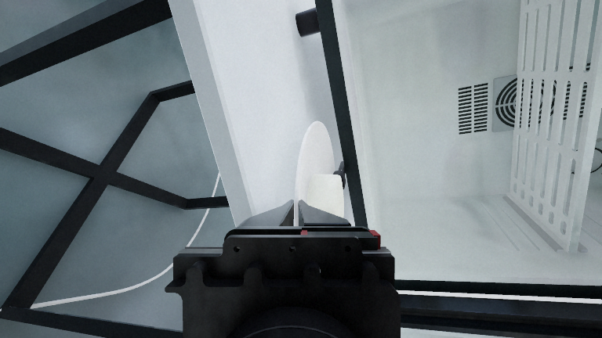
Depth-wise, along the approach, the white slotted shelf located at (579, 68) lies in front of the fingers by 3.9 inches.
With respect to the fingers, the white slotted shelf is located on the right.
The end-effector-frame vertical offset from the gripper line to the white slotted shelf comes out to 5.9 inches up.
